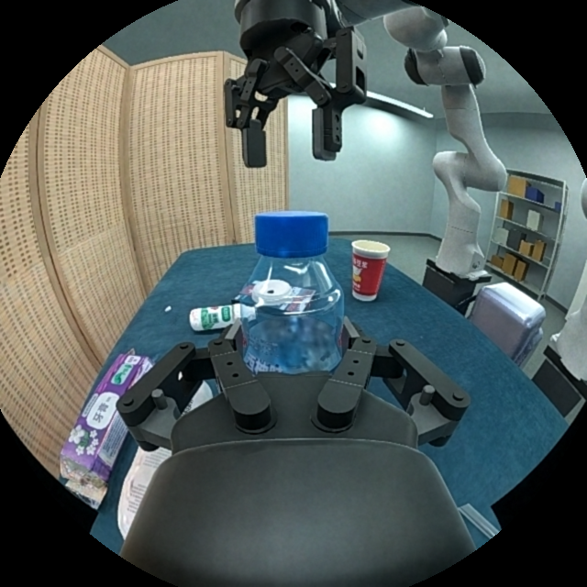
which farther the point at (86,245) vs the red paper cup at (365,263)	The point at (86,245)
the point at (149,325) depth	36.8 cm
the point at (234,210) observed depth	97.2 cm
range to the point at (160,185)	77.8 cm
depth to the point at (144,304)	43.6 cm
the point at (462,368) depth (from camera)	25.6 cm
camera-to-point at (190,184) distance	83.2 cm
